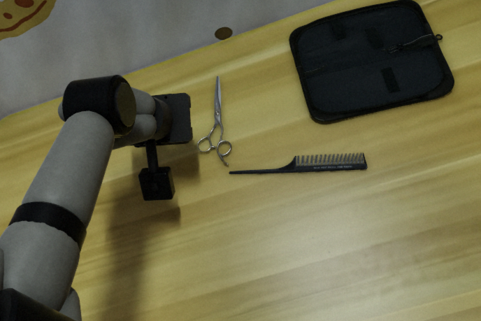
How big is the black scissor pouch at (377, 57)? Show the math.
True size ≈ 21.4 cm
Endpoints: (299, 77), (438, 43)
Size in the image = √((438 − 299)² + (77 − 43)²) = 143 px
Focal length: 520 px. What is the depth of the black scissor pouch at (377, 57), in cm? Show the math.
Depth = focal length × true size ÷ size in the image = 520 × 21.4 ÷ 143 = 77.8 cm
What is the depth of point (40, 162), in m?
0.87
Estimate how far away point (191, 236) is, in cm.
74.9
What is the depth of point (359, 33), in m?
0.83
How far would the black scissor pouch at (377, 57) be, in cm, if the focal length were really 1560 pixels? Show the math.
Depth = focal length × true size ÷ size in the image = 1560 × 21.4 ÷ 143 = 233.5 cm
